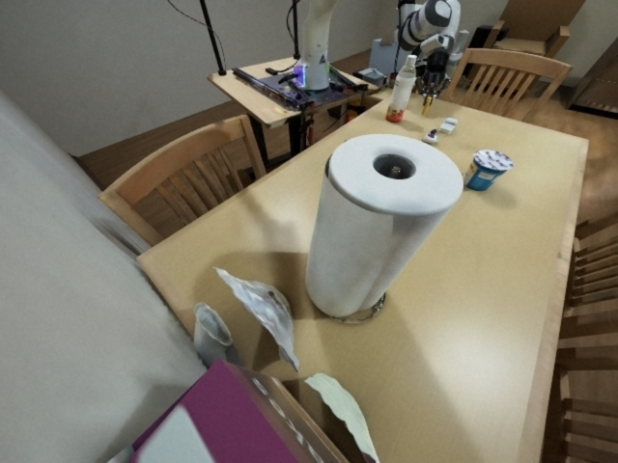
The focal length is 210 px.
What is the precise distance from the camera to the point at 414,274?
1.496ft

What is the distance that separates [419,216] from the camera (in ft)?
0.586

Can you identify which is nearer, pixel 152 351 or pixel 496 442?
pixel 152 351

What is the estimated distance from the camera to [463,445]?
0.976 feet

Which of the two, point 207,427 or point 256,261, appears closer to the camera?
point 207,427

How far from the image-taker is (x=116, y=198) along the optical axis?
489 millimetres

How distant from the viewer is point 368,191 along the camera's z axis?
192 mm

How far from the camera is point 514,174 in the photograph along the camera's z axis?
0.658 metres

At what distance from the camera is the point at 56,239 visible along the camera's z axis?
0.259m

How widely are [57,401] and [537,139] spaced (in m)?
1.253

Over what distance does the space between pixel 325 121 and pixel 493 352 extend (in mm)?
2591

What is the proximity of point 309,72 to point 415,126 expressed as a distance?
21.29 inches

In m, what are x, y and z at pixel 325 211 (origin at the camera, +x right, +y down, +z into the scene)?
(0.019, -0.022, 0.234)

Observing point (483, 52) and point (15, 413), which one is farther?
point (483, 52)

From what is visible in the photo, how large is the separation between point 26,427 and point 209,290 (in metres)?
0.364

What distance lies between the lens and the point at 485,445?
0.297 meters

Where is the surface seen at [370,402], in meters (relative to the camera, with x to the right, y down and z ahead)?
(0.095, 0.265, 0.327)
